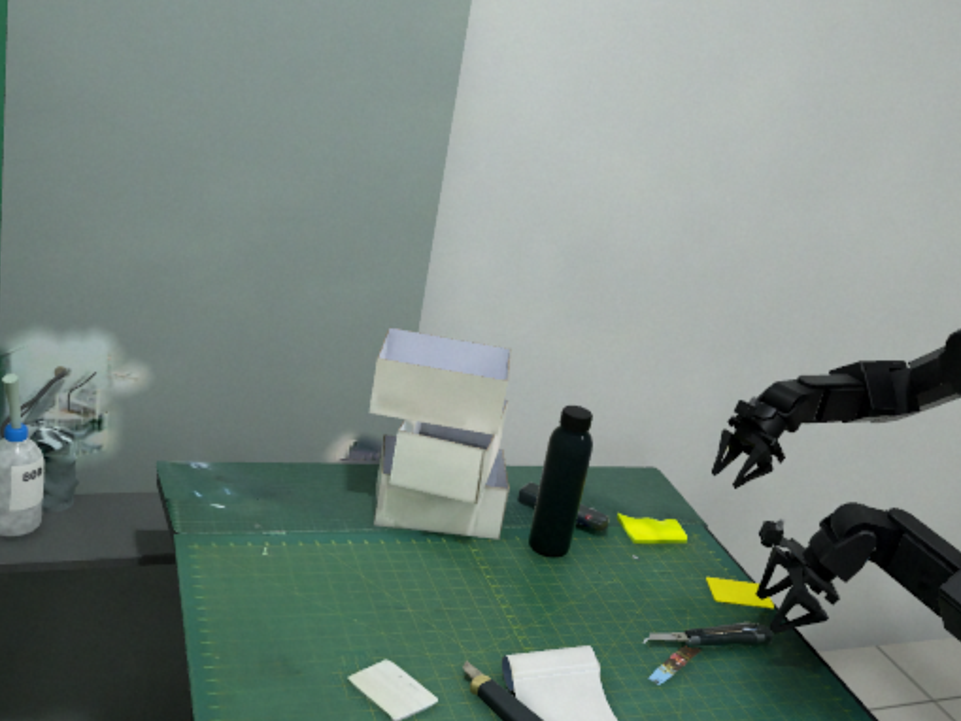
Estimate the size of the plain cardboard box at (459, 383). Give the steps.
True size ≈ 20.2 cm
Opposite edges: (376, 369), (505, 392)
Apparent size = √((505 - 376)² + (392 - 369)²) = 131 px
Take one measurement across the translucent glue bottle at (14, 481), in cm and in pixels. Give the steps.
True size ≈ 16.5 cm
Opposite edges: (12, 535), (16, 441)
Apparent size = √((16 - 12)² + (535 - 441)²) = 94 px
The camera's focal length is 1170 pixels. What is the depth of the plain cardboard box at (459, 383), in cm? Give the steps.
Depth = focal length × true size / apparent size = 1170 × 20.2 / 131 = 180.4 cm
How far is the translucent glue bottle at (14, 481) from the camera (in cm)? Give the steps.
Depth = focal length × true size / apparent size = 1170 × 16.5 / 94 = 205.4 cm
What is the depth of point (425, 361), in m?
1.931
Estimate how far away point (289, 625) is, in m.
1.583
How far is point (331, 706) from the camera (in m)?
1.445
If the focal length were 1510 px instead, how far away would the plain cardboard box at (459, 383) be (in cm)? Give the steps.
Depth = focal length × true size / apparent size = 1510 × 20.2 / 131 = 232.8 cm
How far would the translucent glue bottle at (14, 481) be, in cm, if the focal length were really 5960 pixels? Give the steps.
Depth = focal length × true size / apparent size = 5960 × 16.5 / 94 = 1046.2 cm
